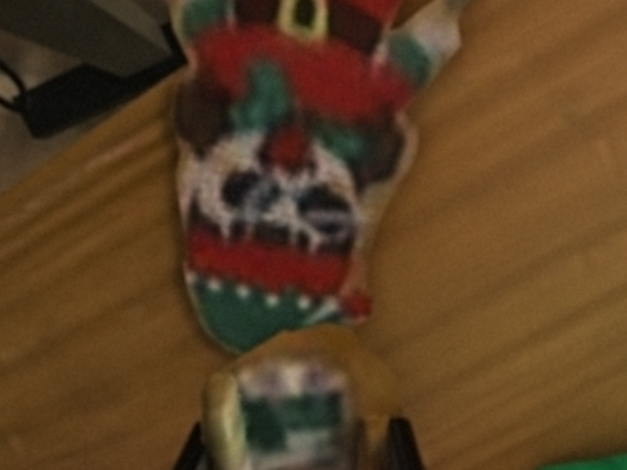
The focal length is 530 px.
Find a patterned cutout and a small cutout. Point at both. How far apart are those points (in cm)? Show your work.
Patterned cutout: at (325, 166), depth ≈ 16.9 cm
Small cutout: at (314, 438), depth ≈ 14.8 cm
Offset across the image ≈ 8.2 cm
Depth offset = 16.9 - 14.8 = 2.1 cm
Total distance = √(offset across the image² + depth offset²) = √(8.2² + 2.1²) = 8.5 cm
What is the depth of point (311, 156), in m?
0.168
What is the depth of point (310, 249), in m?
0.177
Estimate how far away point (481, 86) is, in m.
0.166
